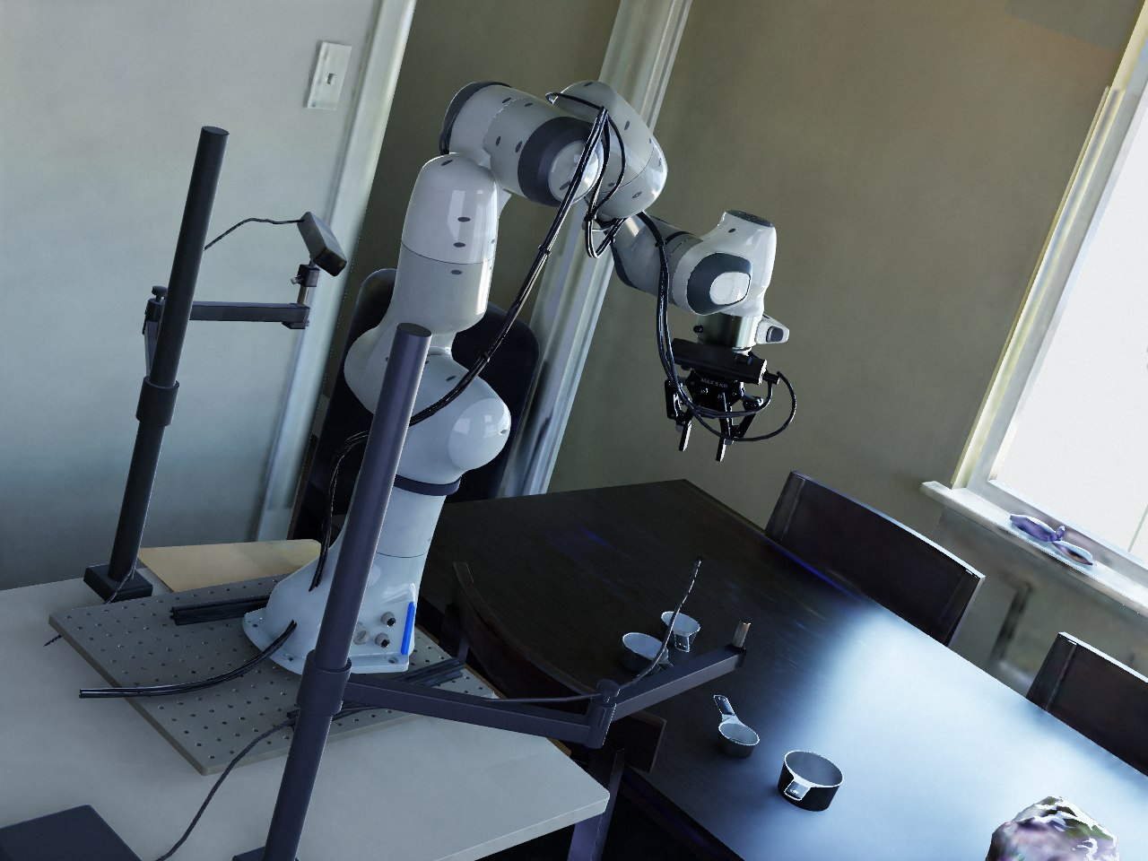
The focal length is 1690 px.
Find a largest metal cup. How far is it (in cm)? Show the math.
Position in the image: (813, 787)
Edge pixels: (782, 767), (834, 794)
Span in the image = sqrt((834 - 782)^2 + (794 - 767)^2) = 59 px
Real span: about 8.0 cm
Depth = focal length * real span / span in the image = 1690 * 8.0 / 59 = 229.2 cm
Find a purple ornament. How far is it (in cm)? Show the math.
Position in the image: (1031, 526)
Edge pixels: (1018, 514), (1092, 557)
Span in the image = sqrt((1092 - 1018)^2 + (557 - 514)^2) = 86 px
Real span: about 17.1 cm
Depth = focal length * real span / span in the image = 1690 * 17.1 / 86 = 336.0 cm
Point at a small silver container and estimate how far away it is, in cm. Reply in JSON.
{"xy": [738, 743], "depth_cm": 240.7}
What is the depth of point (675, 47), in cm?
398.1
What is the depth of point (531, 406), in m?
4.340
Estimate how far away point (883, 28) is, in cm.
362.2
